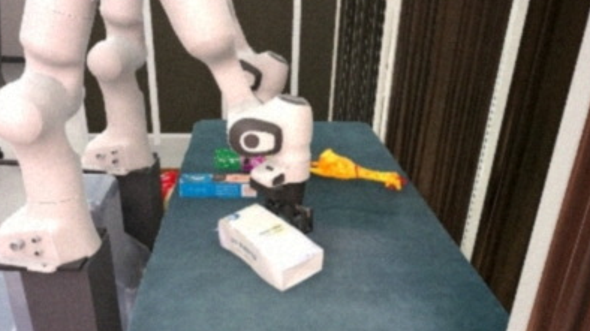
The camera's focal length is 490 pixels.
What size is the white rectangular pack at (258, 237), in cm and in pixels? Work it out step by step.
Physical span ~ 23.2 cm
Opposite edges: (230, 215), (309, 276)
Span in pixels = sqrt((309 - 230)**2 + (276 - 215)**2) = 100 px
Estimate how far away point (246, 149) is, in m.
0.989
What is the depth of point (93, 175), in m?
1.376
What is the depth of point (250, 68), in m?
1.370
